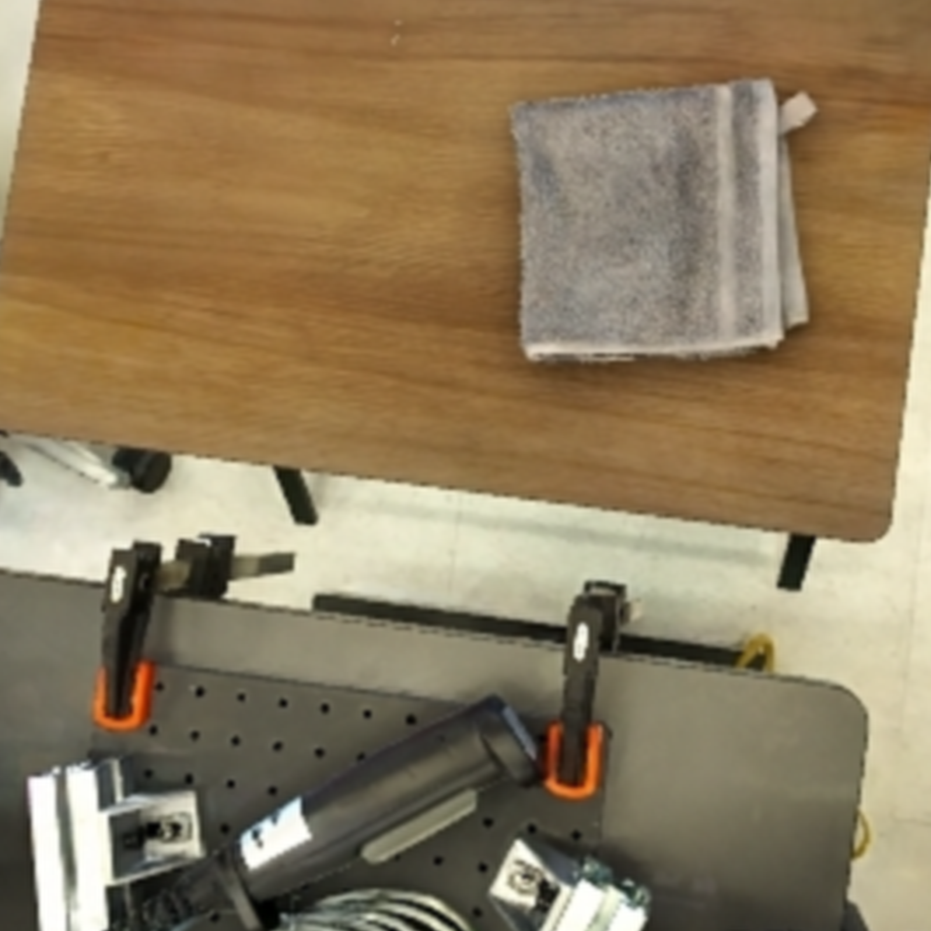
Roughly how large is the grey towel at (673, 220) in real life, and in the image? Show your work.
Actual span: about 17.6 cm
Edges: (521, 227), (794, 216)
Apparent span = sqrt((794 - 521)^2 + (227 - 216)^2) = 273 px
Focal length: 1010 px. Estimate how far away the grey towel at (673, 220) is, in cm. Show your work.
Distance = focal length * actual span / apparent span = 1010 * 17.6 / 273 = 65.1 cm
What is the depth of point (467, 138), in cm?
68.2
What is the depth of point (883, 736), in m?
1.312
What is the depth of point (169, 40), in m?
0.709
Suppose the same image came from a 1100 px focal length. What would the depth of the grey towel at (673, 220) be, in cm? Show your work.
Distance = focal length * actual span / apparent span = 1100 * 17.6 / 273 = 70.9 cm
